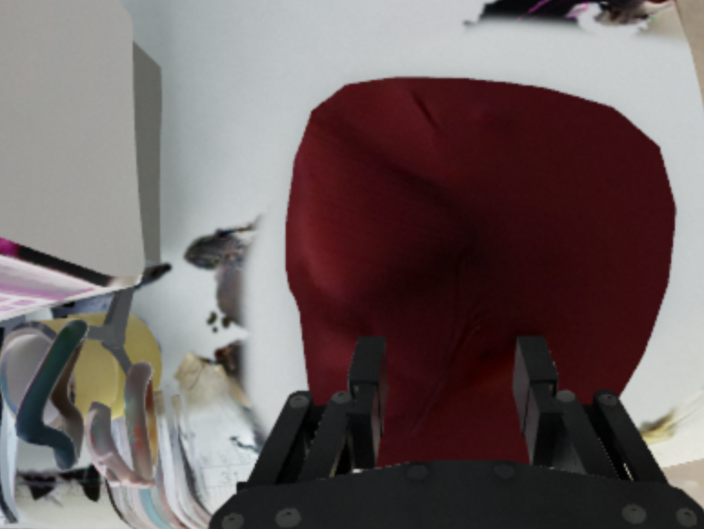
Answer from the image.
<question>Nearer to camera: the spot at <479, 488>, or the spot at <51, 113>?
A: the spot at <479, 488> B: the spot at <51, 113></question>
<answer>A: the spot at <479, 488></answer>
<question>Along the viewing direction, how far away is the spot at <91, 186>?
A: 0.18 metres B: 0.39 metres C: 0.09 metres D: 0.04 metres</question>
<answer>A: 0.18 metres</answer>
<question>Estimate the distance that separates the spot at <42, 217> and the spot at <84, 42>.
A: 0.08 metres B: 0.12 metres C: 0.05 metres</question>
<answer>A: 0.08 metres</answer>
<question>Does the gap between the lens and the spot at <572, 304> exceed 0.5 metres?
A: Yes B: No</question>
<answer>B: No</answer>
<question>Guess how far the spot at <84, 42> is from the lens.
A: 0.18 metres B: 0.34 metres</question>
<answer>A: 0.18 metres</answer>
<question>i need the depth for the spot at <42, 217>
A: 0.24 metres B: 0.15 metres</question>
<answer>B: 0.15 metres</answer>
